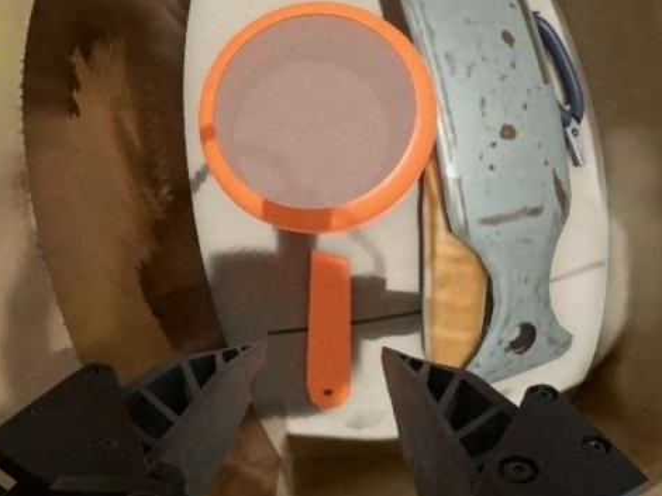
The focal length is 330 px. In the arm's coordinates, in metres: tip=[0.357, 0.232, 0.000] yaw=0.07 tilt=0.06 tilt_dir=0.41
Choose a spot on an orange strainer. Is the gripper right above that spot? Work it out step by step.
Orange strainer: pixel (295, 134)
Spot straight below the gripper: (322, 288)
Offset right in the image ~ -0.016 m
Offset up in the image ~ 0.081 m
Image right, in the arm's axes = (cos(yaw), sin(yaw)) = (cos(0.07), sin(0.07)) = (0.998, 0.070)
Image up, in the arm's axes = (-sin(yaw), cos(yaw)) = (-0.070, 0.998)
Move = offset right * image right + offset up * image up = -0.016 * (0.998, 0.070) + 0.081 * (-0.070, 0.998) = (-0.022, 0.080) m
Goal = tip + move = (0.357, 0.232) + (-0.022, 0.080) = (0.335, 0.312) m
Distance to move = sqrt((-0.022)**2 + 0.080**2) = 0.083 m
Lined up (within 0.02 m)? 0.083 >= 0.02, so no
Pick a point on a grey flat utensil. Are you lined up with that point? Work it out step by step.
Grey flat utensil: pixel (489, 21)
Spot straight below the gripper: (322, 288)
Offset right in the image ~ 0.092 m
Offset up in the image ~ 0.165 m
Image right, in the arm's axes = (cos(yaw), sin(yaw)) = (cos(0.07), sin(0.07)) = (0.998, 0.070)
Image up, in the arm's axes = (-sin(yaw), cos(yaw)) = (-0.070, 0.998)
Move = offset right * image right + offset up * image up = 0.092 * (0.998, 0.070) + 0.165 * (-0.070, 0.998) = (0.080, 0.171) m
Goal = tip + move = (0.357, 0.232) + (0.080, 0.171) = (0.437, 0.403) m
Distance to move = sqrt(0.080**2 + 0.171**2) = 0.189 m
Lined up (within 0.02 m)? 0.189 >= 0.02, so no
